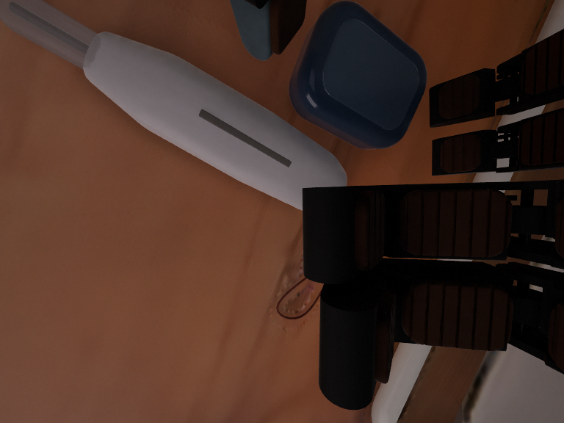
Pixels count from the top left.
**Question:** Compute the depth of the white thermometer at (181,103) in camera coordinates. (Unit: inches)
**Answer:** 3.4 in

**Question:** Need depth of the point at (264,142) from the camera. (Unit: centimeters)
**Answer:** 9.9 cm

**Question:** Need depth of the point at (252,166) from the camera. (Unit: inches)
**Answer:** 4.0 in

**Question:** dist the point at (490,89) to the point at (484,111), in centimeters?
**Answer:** 1.0 cm

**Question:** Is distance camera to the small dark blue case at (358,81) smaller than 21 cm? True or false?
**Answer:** true

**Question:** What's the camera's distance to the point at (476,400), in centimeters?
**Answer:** 14.0 cm

